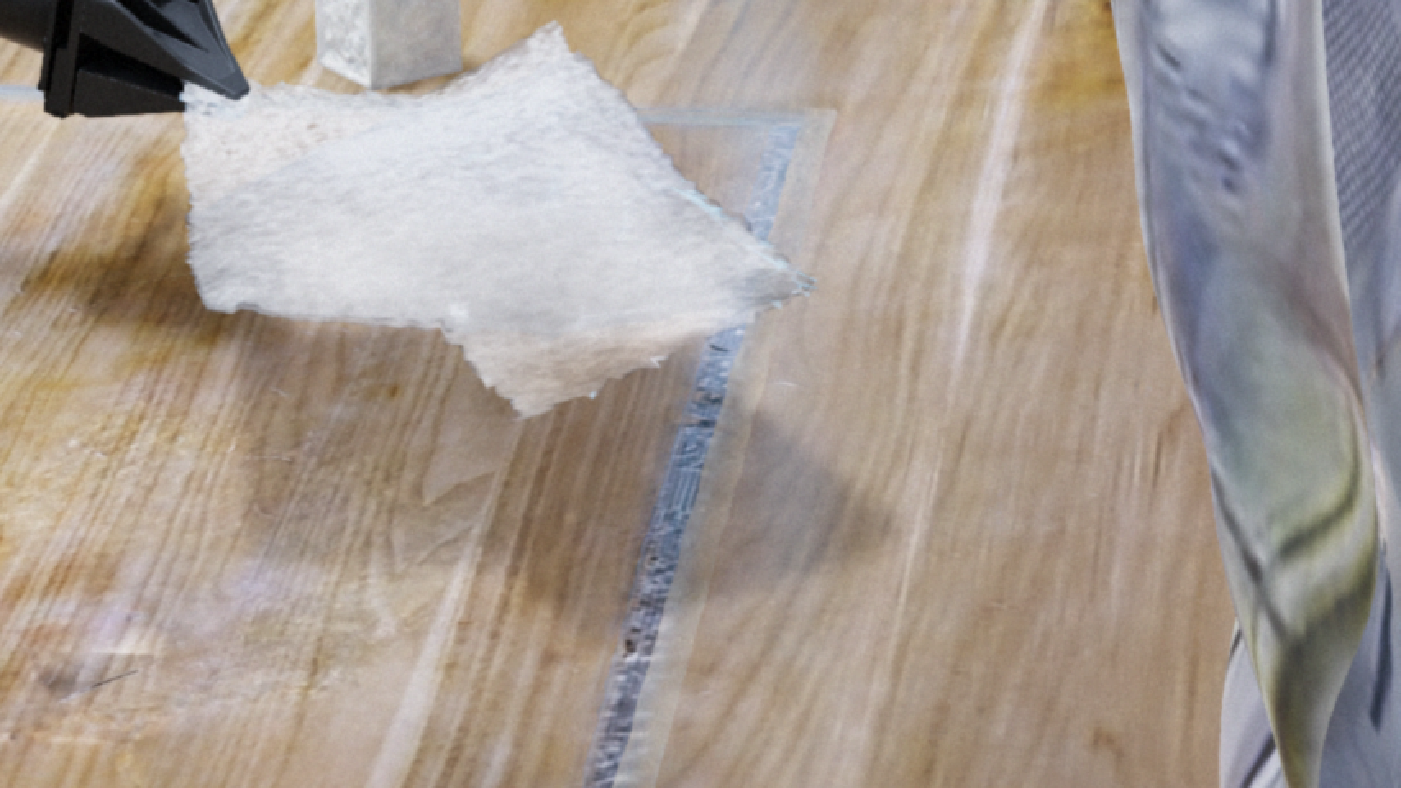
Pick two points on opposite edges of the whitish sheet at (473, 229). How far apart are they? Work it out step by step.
Real span ~ 22.0 cm
Endpoints: (191, 274), (704, 193)
Apparent span = sqrt((704 - 191)**2 + (274 - 193)**2) = 519 px
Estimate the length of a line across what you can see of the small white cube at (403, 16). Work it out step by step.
Real span ~ 7.4 cm
Endpoints: (315, 20), (460, 14)
Apparent span = sqrt((460 - 315)**2 + (20 - 14)**2) = 145 px
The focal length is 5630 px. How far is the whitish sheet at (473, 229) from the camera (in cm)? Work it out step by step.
Distance = focal length * real span / apparent span = 5630 * 22.0 / 519 = 238.7 cm
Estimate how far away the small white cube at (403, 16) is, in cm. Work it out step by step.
Distance = focal length * real span / apparent span = 5630 * 7.4 / 145 = 287.3 cm
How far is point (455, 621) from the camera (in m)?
2.155
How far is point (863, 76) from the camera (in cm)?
274.8
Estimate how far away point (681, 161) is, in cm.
263.7
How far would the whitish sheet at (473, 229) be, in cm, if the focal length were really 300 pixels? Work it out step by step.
Distance = focal length * real span / apparent span = 300 * 22.0 / 519 = 12.7 cm
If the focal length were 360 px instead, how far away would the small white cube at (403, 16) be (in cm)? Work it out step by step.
Distance = focal length * real span / apparent span = 360 * 7.4 / 145 = 18.4 cm
